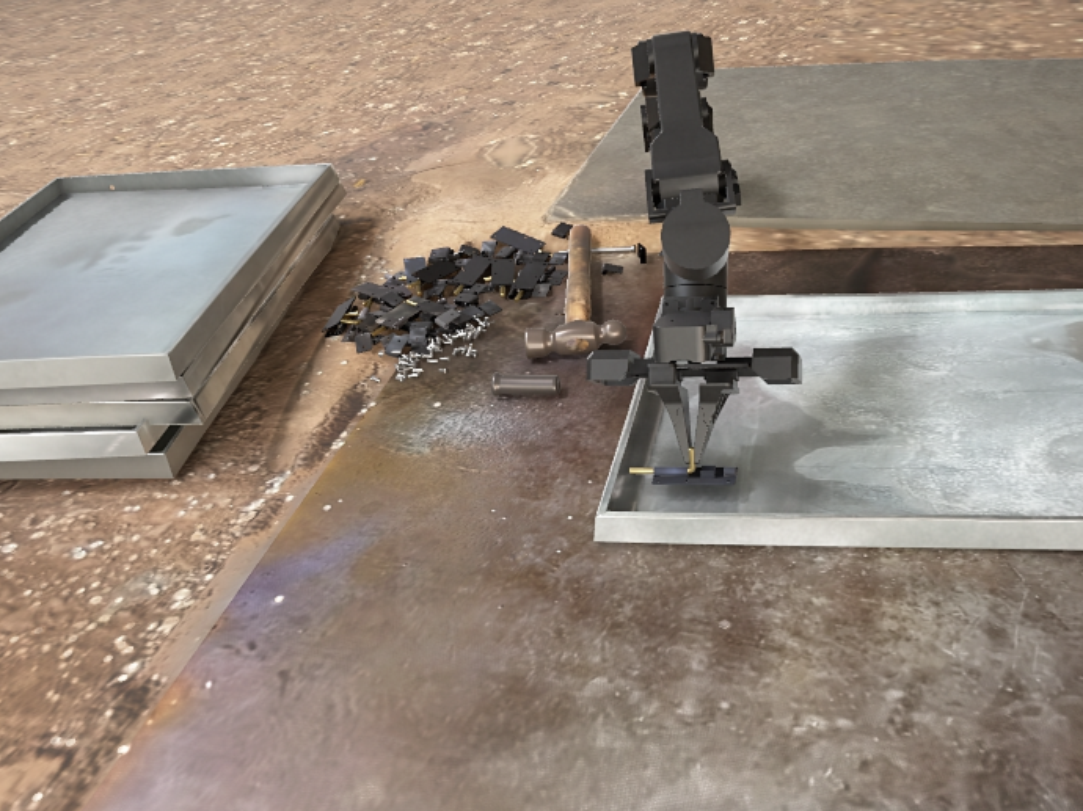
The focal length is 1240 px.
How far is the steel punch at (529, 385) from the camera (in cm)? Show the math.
Actual size ≈ 7.3 cm
Opposite edges: (491, 385), (560, 385)
Size in the image = 560 − 491 = 69 px
Depth = focal length × actual size / size in the image = 1240 × 7.3 / 69 = 131.2 cm
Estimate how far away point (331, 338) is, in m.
1.475
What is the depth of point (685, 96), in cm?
115.4
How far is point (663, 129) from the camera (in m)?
1.130
